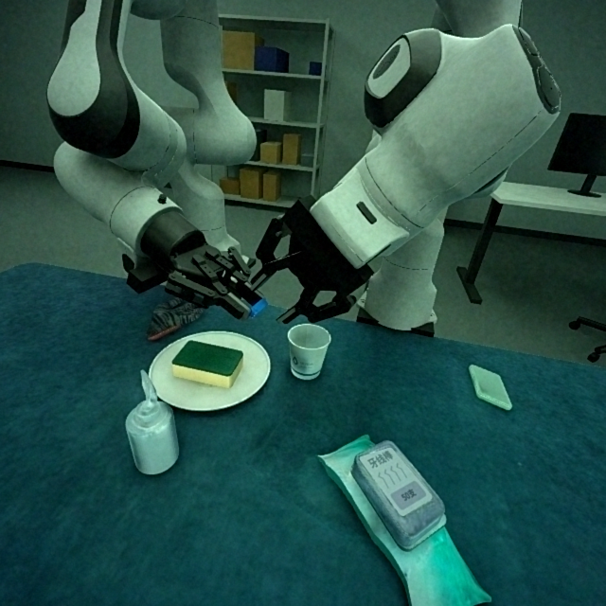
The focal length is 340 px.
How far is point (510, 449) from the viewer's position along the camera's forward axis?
1.692 feet

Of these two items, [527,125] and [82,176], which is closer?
[527,125]

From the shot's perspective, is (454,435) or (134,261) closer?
(134,261)

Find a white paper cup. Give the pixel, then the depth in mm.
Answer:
[301,341], 637 mm

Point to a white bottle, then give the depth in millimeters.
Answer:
[151, 457], 420 millimeters

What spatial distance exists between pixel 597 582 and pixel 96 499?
569mm

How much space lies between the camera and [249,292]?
0.48 m

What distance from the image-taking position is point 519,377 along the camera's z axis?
663 millimetres

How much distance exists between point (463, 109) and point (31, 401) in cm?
65.8

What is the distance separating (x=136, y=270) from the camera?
487 mm

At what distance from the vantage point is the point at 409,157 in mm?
271

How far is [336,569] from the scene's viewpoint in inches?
14.36

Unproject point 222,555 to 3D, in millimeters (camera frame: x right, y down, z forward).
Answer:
(-85, 269, 368)

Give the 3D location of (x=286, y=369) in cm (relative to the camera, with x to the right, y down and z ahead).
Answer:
(-3.0, 12.2, 62.9)

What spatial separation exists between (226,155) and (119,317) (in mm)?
412

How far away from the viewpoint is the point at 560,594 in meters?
0.36

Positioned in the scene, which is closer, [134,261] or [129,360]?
[134,261]

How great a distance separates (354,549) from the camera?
0.38 meters

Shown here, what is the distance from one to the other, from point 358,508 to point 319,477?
69 mm
